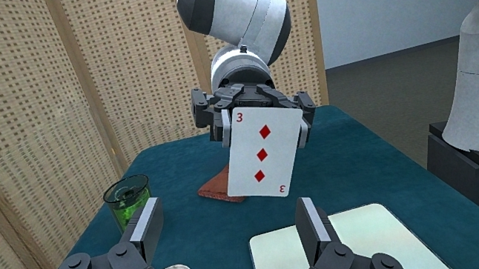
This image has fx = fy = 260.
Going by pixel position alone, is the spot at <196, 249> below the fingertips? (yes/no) yes
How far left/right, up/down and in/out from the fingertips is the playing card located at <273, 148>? 3.9 cm right, 1.0 cm up, 6.1 cm forward
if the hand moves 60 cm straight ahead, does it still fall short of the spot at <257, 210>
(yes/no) no
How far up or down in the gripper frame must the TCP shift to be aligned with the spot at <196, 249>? 24.9 cm down
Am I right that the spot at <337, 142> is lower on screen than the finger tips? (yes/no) no
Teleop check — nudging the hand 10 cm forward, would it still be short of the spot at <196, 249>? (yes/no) yes
